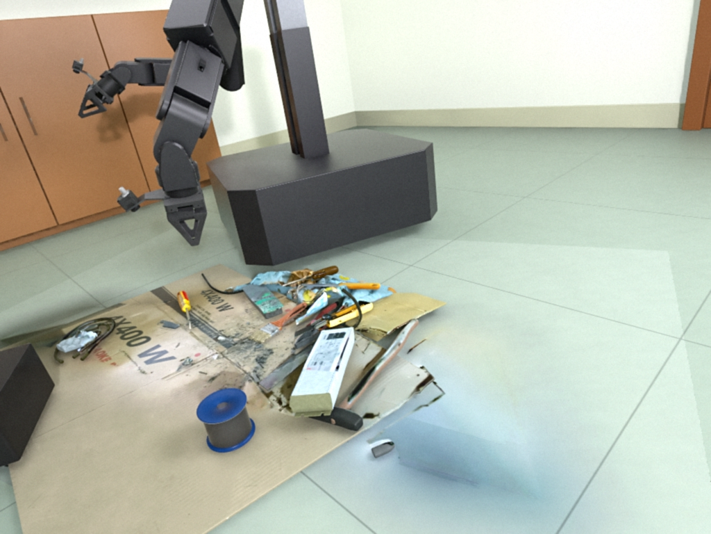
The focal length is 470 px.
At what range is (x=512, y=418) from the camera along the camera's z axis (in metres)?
0.701

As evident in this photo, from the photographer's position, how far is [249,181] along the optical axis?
1245 millimetres

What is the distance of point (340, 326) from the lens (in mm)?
986

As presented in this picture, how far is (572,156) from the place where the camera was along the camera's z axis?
196.2cm

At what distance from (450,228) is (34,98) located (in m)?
1.649

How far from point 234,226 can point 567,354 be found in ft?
2.872

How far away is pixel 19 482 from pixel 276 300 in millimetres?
555

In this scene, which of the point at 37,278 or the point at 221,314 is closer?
the point at 221,314

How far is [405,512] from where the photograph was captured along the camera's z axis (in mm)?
586

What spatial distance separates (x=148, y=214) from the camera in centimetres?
207.2

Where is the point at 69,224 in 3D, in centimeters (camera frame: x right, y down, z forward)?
(-123.0, -18.4, 202.6)

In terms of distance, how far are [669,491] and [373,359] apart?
0.463m

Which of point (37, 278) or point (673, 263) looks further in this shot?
point (37, 278)

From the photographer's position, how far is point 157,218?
6.525 ft

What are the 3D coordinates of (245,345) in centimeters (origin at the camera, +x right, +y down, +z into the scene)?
(-22.7, 16.1, 97.2)

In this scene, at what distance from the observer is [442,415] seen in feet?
2.382

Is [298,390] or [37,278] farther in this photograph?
[37,278]
